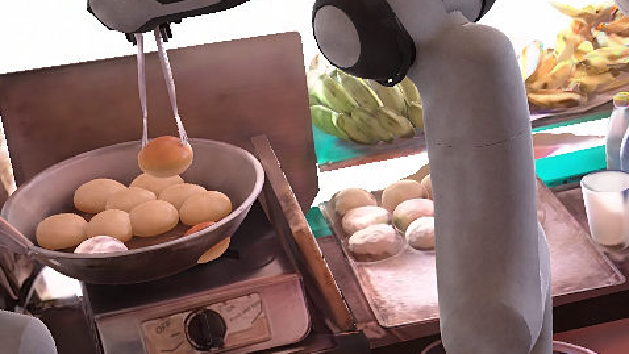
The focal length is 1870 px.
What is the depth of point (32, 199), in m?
2.746
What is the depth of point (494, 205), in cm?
192.2
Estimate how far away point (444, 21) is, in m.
1.899
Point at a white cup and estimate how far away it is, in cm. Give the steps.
Pixel: (613, 195)
Edge pixels: (606, 170), (622, 249)
Apparent size = sqrt((622 - 606)^2 + (249 - 170)^2) = 81 px
Real size: about 12.1 cm
Depth = focal length * real size / apparent size = 1870 * 12.1 / 81 = 279.3 cm
